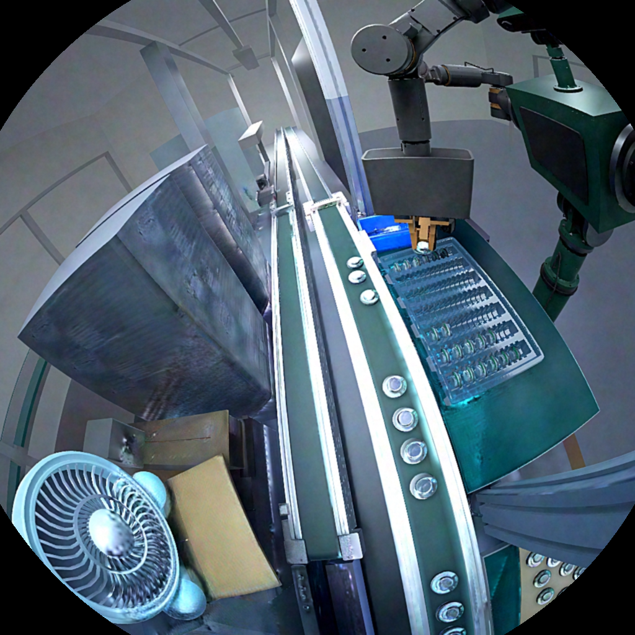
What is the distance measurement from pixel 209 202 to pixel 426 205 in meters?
0.386

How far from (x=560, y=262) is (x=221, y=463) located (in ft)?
2.990

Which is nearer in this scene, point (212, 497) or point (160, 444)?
point (212, 497)

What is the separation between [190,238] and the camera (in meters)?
0.354

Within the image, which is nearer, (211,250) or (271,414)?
(211,250)

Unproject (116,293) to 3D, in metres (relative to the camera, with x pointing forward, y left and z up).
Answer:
(0.233, 0.236, 0.028)

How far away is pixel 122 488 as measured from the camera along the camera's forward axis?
208 millimetres

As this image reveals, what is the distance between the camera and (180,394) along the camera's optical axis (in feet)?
1.389

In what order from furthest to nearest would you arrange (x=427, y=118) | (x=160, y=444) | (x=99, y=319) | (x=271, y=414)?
(x=271, y=414), (x=160, y=444), (x=99, y=319), (x=427, y=118)

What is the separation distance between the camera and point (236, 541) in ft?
0.759

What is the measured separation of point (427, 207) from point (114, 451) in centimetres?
65.0

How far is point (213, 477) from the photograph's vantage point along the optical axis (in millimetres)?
298

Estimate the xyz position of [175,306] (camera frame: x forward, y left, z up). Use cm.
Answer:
(27.4, 17.2, 1.3)

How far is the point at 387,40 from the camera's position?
109mm

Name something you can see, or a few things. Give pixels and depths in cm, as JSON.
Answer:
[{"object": "desk fan", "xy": [127, 528], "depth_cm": 16.5}, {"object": "carton", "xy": [209, 500], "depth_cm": 27.6}, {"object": "round silvery disc", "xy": [418, 488], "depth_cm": 22.6}]

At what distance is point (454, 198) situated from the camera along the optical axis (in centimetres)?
26.5

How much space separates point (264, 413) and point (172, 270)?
0.391 meters

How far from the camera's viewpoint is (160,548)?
7.83 inches
